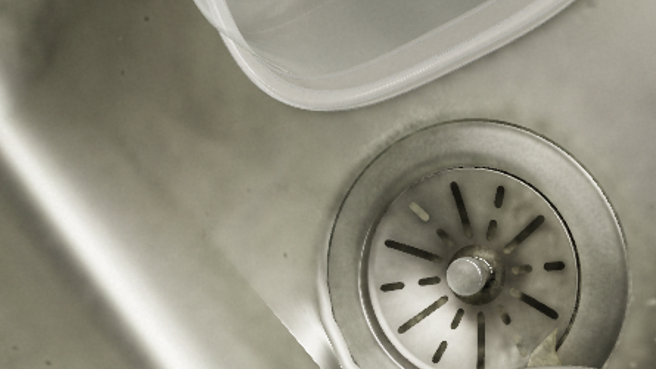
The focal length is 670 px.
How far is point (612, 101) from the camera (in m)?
0.217
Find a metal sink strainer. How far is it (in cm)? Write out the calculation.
Pixel: (447, 241)
Opposite edges: (370, 302), (573, 242)
Size in pixels = √((573 - 370)² + (302 - 242)²) = 212 px
Actual size ≈ 8.3 cm
Distance = focal length × actual size / size in pixels = 670 × 8.3 / 212 = 26.2 cm
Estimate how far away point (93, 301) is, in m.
0.293
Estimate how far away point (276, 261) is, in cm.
28.0
